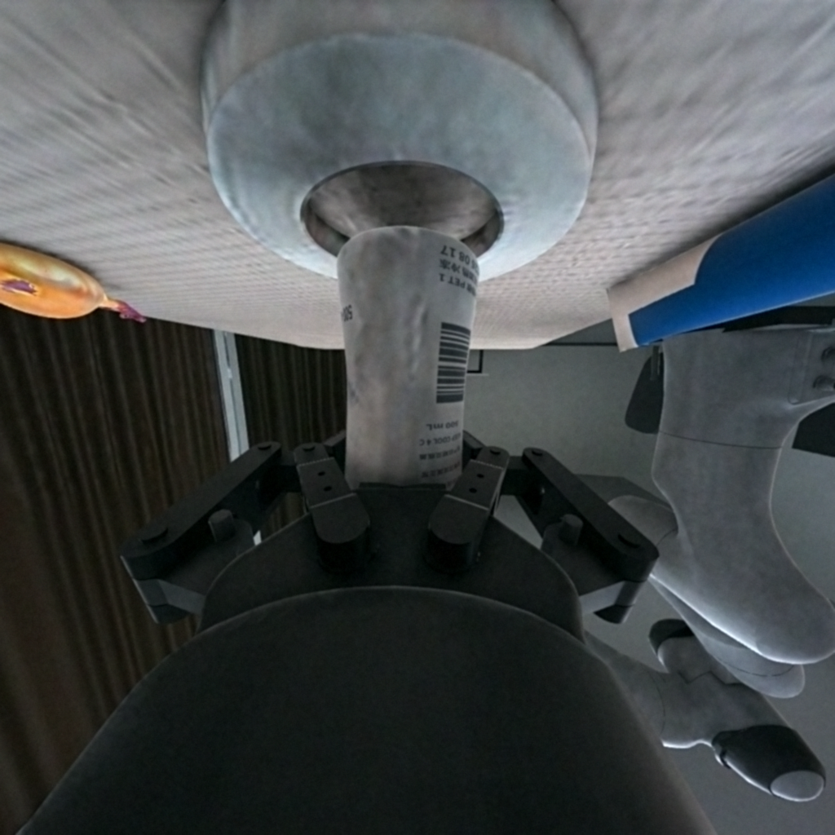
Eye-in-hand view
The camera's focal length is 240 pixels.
Q1. How far sideways must you move the gripper to be aligned with the orange rubber chicken toy at pixel [27, 290] (metres)? Format: JSON Use signs: + is right.
A1. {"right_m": -0.222}

Q2. Up or down in my own frame, to aim at the orange rubber chicken toy at pixel [27, 290]? Format: JSON
A2. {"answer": "up"}

Q3. In the approach direction, what's the distance between the fingertips and the orange rubber chicken toy at pixel [27, 290] (metres)? Format: JSON
A3. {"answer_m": 0.025}

